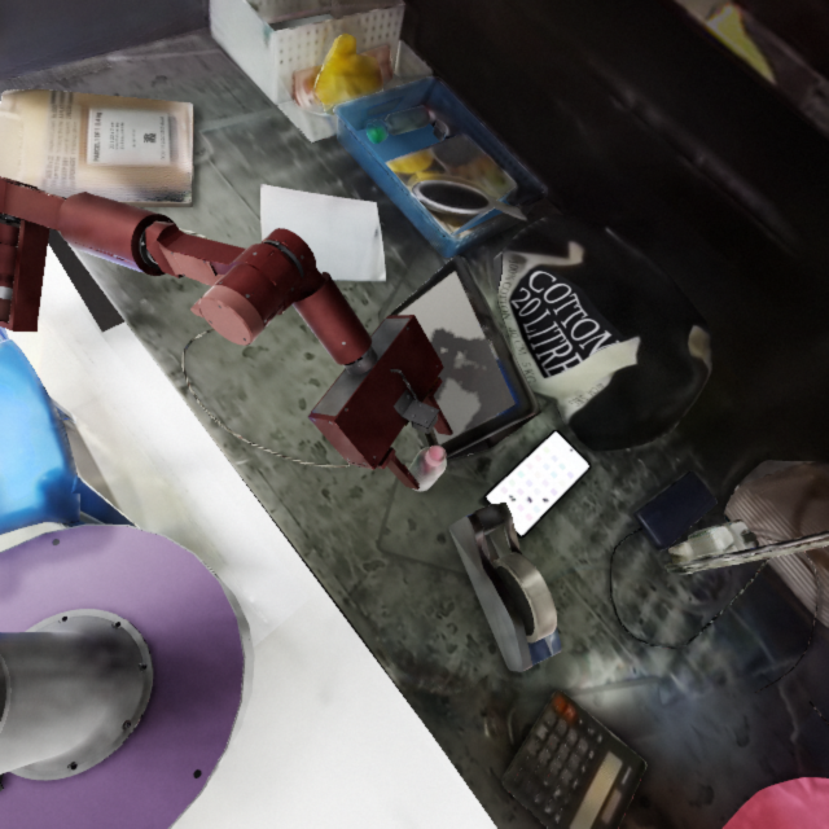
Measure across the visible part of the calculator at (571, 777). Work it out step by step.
True span: about 13.0 cm
Edge pixels: (537, 818), (610, 731)
Span in pixels = sqrt((610 - 537)^2 + (818 - 731)^2) = 114 px
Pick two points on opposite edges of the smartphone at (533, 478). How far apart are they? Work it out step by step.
True span: about 8.0 cm
Edge pixels: (518, 463), (558, 503)
Span in pixels = sqrt((558 - 518)^2 + (503 - 463)^2) = 57 px
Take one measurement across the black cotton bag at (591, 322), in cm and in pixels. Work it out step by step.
True span: about 38.1 cm
Edge pixels: (511, 239), (683, 418)
Span in pixels = sqrt((683 - 511)^2 + (418 - 239)^2) = 248 px
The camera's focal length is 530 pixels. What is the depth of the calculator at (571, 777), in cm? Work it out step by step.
Depth = focal length * true span / span in pixels = 530 * 13.0 / 114 = 60.4 cm
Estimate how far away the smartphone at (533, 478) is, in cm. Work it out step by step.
Depth = focal length * true span / span in pixels = 530 * 8.0 / 57 = 74.4 cm
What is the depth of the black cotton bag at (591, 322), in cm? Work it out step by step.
Depth = focal length * true span / span in pixels = 530 * 38.1 / 248 = 81.4 cm
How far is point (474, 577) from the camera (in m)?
0.674
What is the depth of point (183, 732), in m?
0.893
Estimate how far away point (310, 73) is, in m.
0.945
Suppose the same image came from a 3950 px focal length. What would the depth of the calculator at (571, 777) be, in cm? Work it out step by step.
Depth = focal length * true span / span in pixels = 3950 * 13.0 / 114 = 450.4 cm
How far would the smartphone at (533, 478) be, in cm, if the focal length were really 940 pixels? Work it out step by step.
Depth = focal length * true span / span in pixels = 940 * 8.0 / 57 = 131.9 cm
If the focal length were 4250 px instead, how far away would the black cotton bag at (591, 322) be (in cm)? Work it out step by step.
Depth = focal length * true span / span in pixels = 4250 * 38.1 / 248 = 652.9 cm
